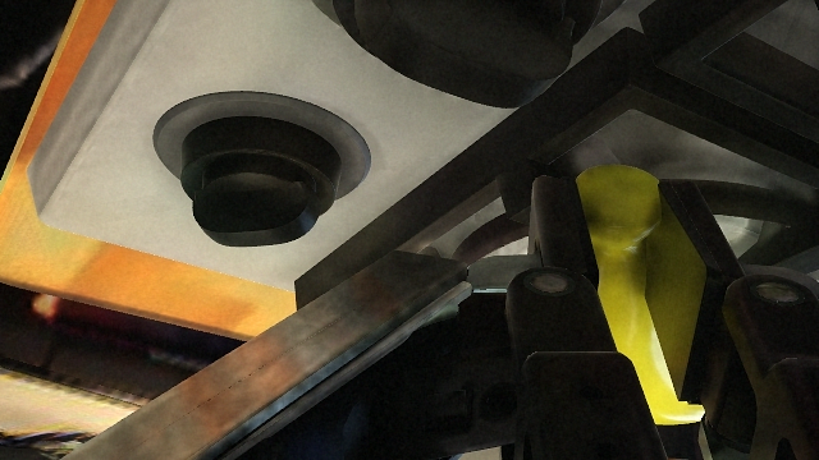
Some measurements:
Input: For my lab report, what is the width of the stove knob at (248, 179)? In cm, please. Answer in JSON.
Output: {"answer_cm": 3.5}
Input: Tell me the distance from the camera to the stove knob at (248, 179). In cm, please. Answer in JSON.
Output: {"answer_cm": 20.5}
